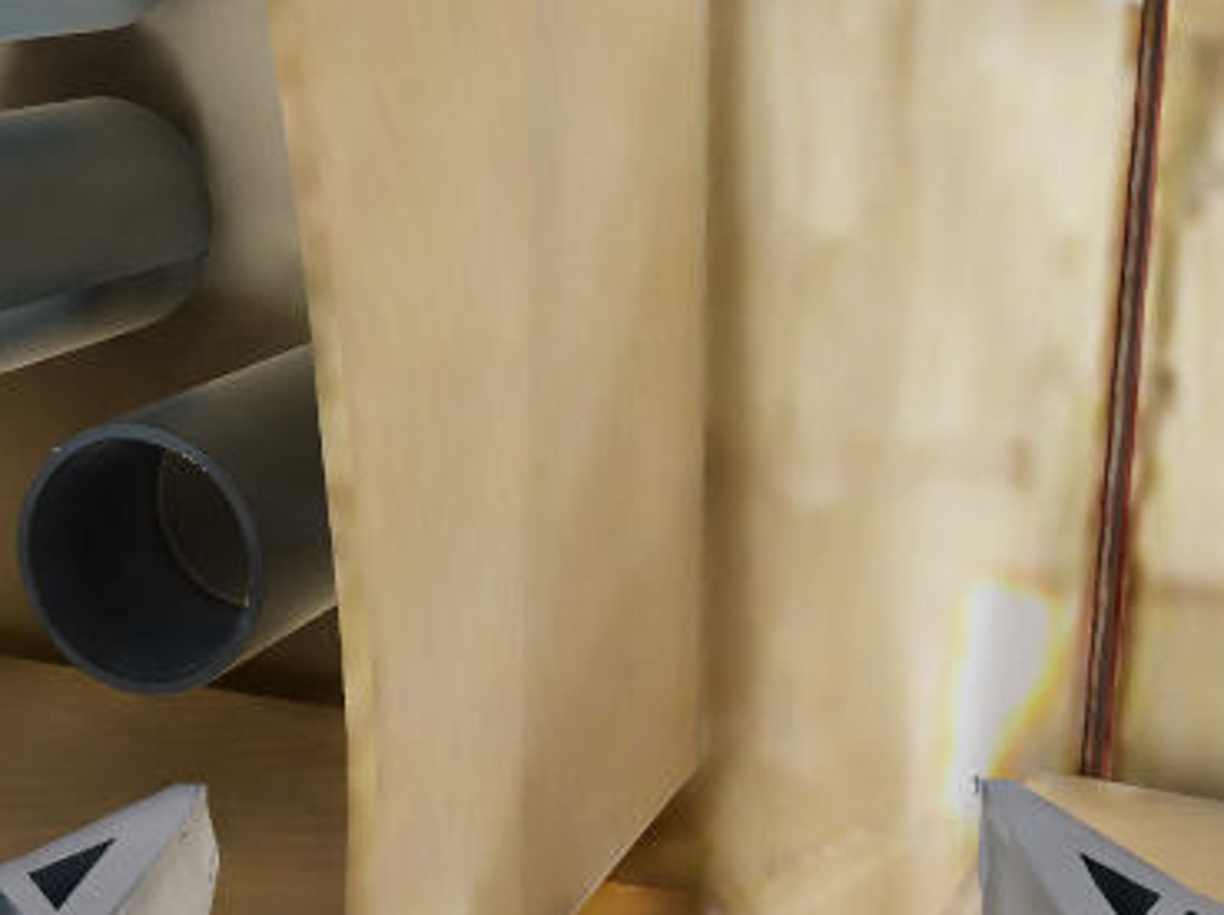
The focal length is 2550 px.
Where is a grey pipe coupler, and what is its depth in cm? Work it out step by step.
Pixel: (140, 532)
Endpoints: (144, 408), (241, 661)
Apparent size = √((241 - 144)² + (661 - 408)²) = 271 px
Actual size ≈ 2.7 cm
Depth = focal length × actual size / apparent size = 2550 × 2.7 / 271 = 25.4 cm
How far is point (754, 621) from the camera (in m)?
0.288
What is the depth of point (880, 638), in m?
0.283
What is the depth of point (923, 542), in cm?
28.0
